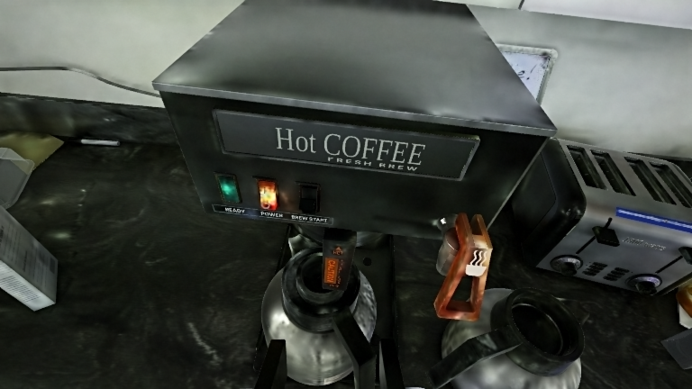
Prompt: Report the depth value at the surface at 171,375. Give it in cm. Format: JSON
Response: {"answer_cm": 44.3}

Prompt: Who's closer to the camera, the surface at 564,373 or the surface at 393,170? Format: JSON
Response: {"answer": "surface at 393,170"}

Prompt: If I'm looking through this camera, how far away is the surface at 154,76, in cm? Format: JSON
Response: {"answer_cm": 69.5}

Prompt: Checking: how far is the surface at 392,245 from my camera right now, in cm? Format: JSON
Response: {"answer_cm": 60.3}

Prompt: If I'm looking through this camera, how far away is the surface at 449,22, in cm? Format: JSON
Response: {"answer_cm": 27.8}

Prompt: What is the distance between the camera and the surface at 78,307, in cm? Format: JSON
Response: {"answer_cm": 49.9}

